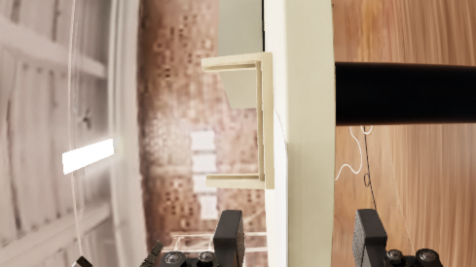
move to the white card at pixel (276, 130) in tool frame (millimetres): left by 11, up by 5, forward by 94
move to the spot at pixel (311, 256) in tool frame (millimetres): right by 8, down by 46, forward by 43
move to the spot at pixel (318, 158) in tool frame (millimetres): right by 10, up by 7, forward by 51
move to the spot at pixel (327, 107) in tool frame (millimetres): right by 14, up by 30, forward by 57
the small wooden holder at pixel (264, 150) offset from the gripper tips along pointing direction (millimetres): 143
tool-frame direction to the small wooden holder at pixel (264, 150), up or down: down
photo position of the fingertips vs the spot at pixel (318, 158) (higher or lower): lower
